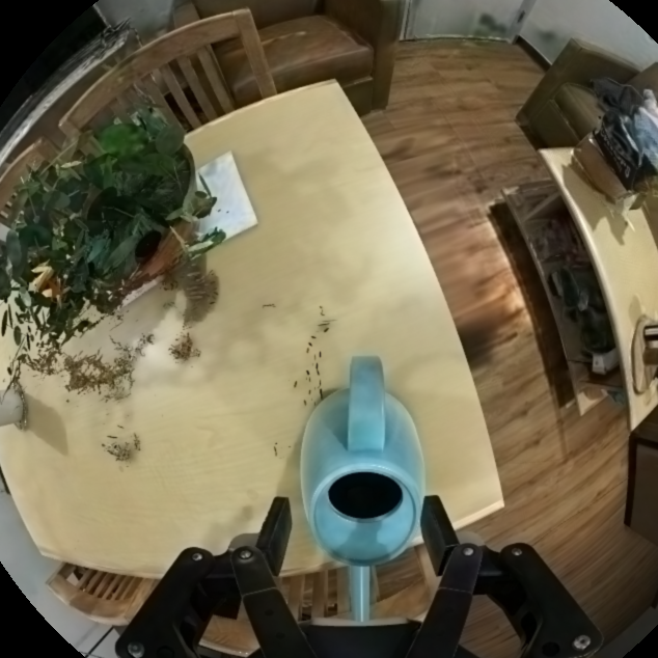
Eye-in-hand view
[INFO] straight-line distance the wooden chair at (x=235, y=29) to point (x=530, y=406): 156.4 cm
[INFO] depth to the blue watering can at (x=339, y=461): 18.4 cm
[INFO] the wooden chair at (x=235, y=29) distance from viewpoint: 33.7 cm
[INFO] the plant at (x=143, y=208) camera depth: 25.1 cm
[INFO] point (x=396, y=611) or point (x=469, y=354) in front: Point (x=396, y=611)
